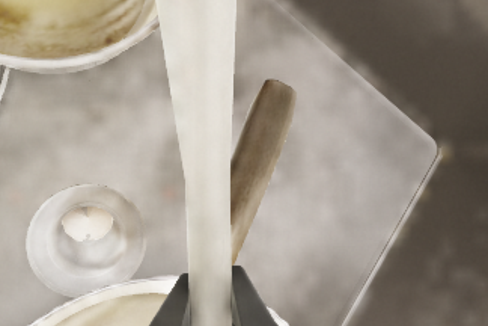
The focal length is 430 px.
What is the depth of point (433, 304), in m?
0.354
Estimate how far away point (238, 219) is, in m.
0.294
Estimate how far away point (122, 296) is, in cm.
32.5
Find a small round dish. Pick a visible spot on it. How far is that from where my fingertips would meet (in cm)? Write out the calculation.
Where the fingertips would meet: pixel (211, 285), depth ~ 12.6 cm
Small round dish: pixel (65, 261), depth ~ 36.0 cm
Forward = object depth - fingertip depth = 36.0 - 12.6 = 23.4 cm
Right of the fingertips ~ -12.6 cm
Down from the fingertips ~ 4.2 cm
Total distance = sqrt(forward**2 + right**2 + down**2) = sqrt(23.4**2 + (-12.6)**2 + 4.2**2) = 26.9 cm
